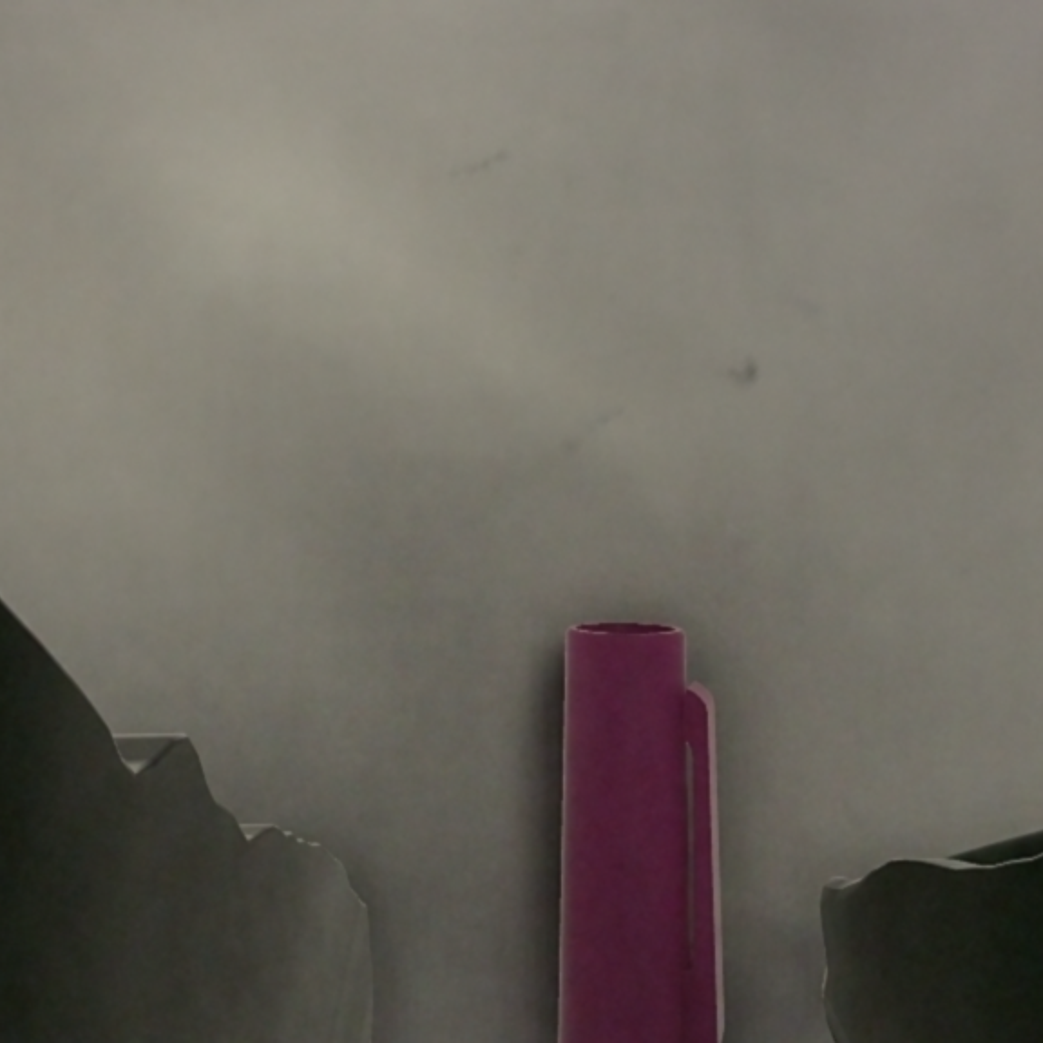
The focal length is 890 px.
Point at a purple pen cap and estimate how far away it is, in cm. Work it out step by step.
Pixel: (616, 995)
Edge pixels: (563, 832), (718, 832)
Size in the image = 718 - 563 = 155 px
Real size ≈ 1.4 cm
Depth = focal length · real size / size in the image = 890 · 1.4 / 155 = 8.0 cm
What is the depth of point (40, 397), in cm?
8.9
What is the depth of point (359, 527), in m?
0.088
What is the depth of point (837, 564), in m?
0.087
